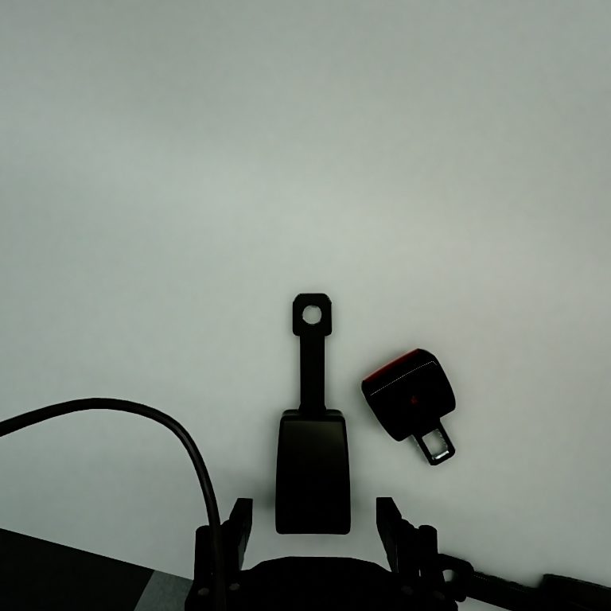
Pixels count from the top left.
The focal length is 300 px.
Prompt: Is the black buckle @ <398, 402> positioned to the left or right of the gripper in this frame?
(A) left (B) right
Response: B

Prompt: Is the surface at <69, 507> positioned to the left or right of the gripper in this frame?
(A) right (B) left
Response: B

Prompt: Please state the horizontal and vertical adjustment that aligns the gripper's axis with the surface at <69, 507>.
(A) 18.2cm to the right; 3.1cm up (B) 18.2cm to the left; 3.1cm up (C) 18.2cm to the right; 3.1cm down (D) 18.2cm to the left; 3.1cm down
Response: D

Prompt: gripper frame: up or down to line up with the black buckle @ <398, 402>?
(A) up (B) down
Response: A

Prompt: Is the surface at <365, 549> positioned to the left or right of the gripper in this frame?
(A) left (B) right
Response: B

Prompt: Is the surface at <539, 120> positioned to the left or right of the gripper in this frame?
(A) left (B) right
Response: B

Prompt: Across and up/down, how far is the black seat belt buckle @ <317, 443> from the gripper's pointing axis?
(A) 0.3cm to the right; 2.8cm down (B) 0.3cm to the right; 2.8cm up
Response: B

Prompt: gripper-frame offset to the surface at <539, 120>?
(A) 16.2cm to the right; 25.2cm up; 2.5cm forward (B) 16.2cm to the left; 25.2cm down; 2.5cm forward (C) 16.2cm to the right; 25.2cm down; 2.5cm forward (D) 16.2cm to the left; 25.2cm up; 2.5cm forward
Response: A

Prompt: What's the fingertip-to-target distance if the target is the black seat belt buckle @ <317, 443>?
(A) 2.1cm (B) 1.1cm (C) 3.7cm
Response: C

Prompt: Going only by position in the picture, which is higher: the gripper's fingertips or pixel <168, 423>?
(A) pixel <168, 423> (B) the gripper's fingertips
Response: A

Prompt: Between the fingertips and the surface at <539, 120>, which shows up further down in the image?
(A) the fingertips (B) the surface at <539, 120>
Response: A

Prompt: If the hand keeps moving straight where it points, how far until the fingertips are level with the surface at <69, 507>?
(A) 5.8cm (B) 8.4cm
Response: A

